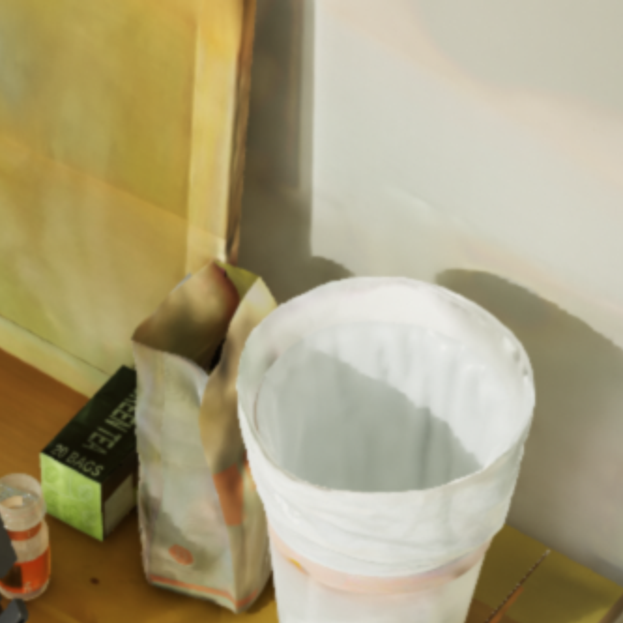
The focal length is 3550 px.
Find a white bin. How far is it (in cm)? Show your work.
Position in the image: (345, 429)
Edges: (263, 507), (521, 458)
Size in pixels = sqrt((521 - 263)^2 + (507 - 458)^2) = 263 px
True size ≈ 22.2 cm
Distance = focal length * true size / size in pixels = 3550 * 22.2 / 263 = 299.7 cm
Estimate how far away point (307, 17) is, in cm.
302.9
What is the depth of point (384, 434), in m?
3.12
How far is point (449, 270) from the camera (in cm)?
312.0
